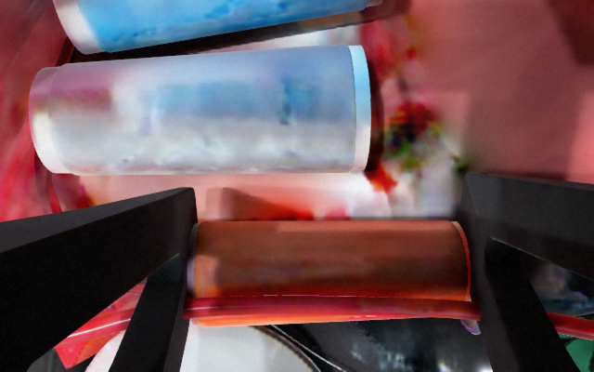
Where along the depth axis is the white thread spool at pixel column 146, row 96, counting from the camera? Reply in plain English.
Answer: It's about 85 mm away.
Give me the width of the white thread spool at pixel column 146, row 96, please. Reply in plain English.
Answer: Roughly 20 mm.
Okay, and how long is the white thread spool at pixel column 146, row 96? Reply in plain English.
Answer: 56 mm end to end.
